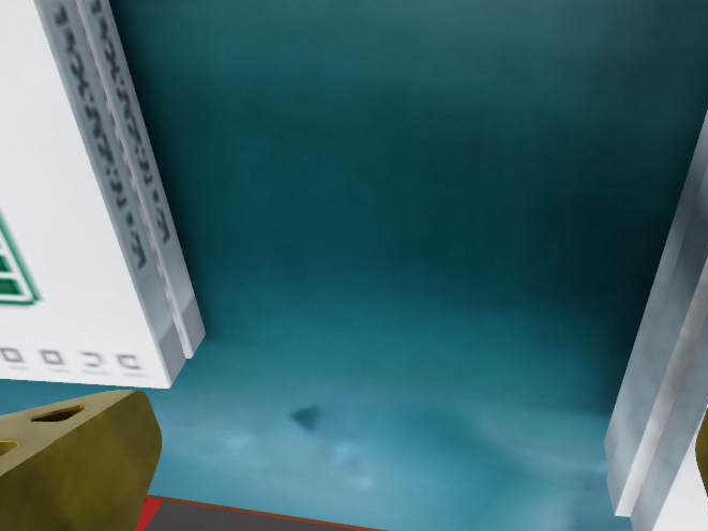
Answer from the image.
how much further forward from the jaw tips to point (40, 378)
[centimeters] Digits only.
5.5
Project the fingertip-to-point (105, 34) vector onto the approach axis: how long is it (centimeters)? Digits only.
7.0
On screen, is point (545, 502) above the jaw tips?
no
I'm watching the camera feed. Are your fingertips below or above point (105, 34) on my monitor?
below
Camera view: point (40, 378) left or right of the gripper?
left
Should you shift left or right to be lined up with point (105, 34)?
left
